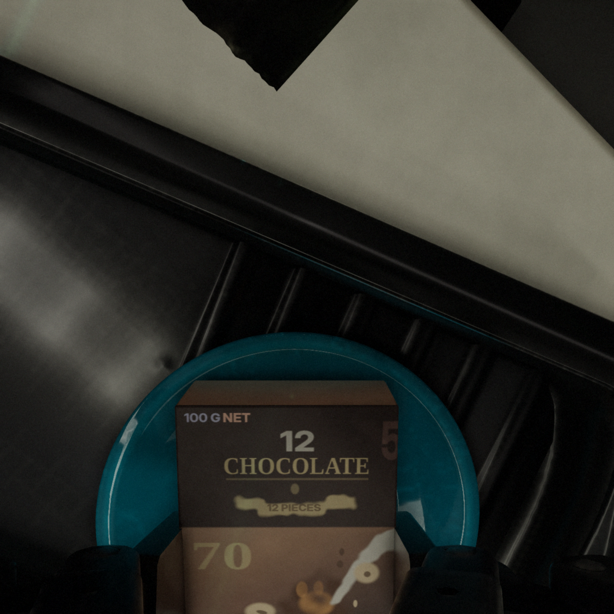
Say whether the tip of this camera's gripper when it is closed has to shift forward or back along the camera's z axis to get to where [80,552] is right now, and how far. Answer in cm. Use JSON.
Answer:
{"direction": "back", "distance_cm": 4.5}

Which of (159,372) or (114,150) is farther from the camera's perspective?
(159,372)

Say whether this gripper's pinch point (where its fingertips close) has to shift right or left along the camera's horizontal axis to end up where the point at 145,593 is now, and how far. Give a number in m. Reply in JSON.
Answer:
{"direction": "left", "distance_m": 0.024}

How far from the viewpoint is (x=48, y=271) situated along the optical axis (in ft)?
0.473

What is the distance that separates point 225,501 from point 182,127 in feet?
0.307

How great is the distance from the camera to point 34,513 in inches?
6.04

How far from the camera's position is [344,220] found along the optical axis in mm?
116

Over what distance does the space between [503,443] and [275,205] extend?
0.303 feet

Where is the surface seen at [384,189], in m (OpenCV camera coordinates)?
(0.021, -0.031, 0.144)

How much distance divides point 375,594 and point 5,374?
11.1cm

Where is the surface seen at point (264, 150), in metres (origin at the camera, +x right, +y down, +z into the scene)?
(-0.011, -0.041, 0.143)

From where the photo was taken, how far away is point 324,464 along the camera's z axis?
0.114m

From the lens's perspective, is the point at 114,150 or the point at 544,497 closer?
the point at 114,150

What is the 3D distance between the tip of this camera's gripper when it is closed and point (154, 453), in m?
0.041

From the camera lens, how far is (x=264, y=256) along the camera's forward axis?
0.144 meters

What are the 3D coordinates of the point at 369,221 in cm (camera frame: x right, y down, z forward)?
(1.4, -1.8, 11.7)

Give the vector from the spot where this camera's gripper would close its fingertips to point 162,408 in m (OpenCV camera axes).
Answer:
(-0.032, -0.034, 0.000)

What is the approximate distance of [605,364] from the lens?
11.8 cm

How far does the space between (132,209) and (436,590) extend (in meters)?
0.116

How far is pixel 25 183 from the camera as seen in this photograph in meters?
0.141

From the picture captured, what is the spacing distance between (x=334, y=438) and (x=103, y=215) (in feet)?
0.274

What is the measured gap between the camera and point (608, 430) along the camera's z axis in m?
0.130

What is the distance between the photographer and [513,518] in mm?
154

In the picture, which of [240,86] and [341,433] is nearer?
[341,433]

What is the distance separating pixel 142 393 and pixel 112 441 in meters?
0.016
